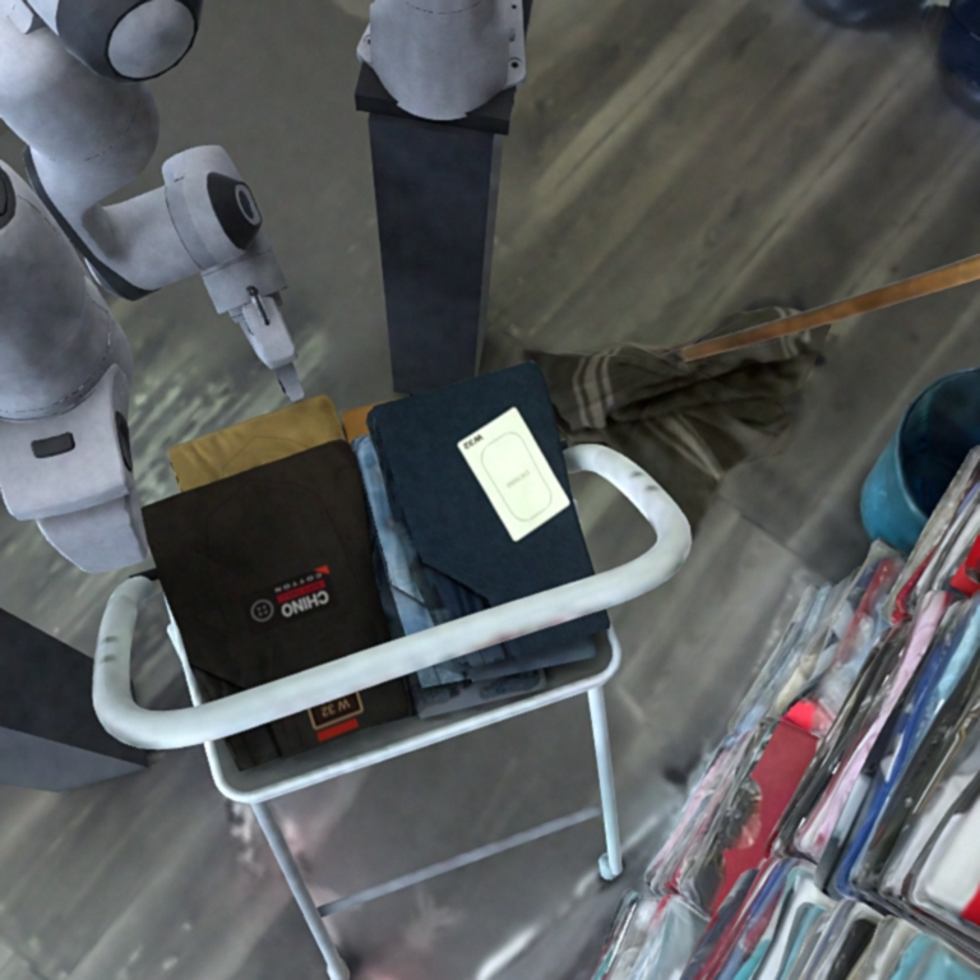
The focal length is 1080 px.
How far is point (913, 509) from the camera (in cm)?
160.6
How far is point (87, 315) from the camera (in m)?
0.55
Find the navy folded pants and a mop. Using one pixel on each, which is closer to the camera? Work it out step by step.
Navy folded pants: at (458, 525), depth ~ 99.5 cm
Mop: at (710, 428), depth ~ 186.7 cm
Comparison: 99.5 < 186.7
Closer to the camera: navy folded pants
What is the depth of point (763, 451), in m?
1.89
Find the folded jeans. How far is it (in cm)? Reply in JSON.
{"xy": [408, 609], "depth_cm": 99.9}
